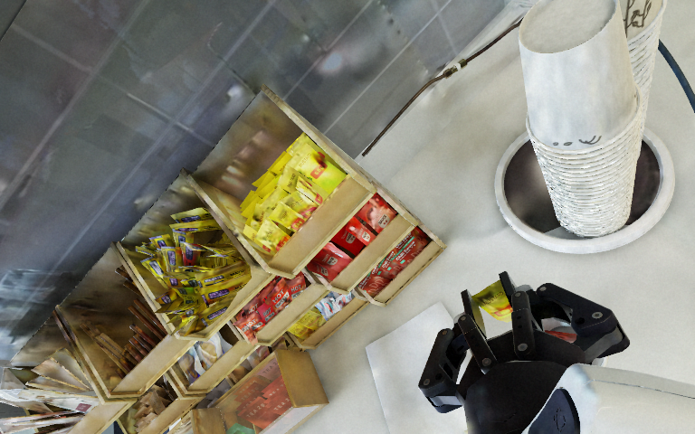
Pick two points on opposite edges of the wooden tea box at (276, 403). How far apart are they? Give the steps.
Actual size ≈ 14.3 cm
Endpoints: (250, 371), (296, 429)
Size in the image = sqrt((296 - 250)^2 + (429 - 371)^2) = 74 px
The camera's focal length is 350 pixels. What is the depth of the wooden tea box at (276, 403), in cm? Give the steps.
Distance = focal length * actual size / size in the image = 350 * 14.3 / 74 = 67.6 cm
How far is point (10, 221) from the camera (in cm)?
48.3
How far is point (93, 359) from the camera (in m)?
0.544
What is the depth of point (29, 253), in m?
0.524
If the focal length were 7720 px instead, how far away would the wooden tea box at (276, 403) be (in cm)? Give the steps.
Distance = focal length * actual size / size in the image = 7720 * 14.3 / 74 = 1491.8 cm
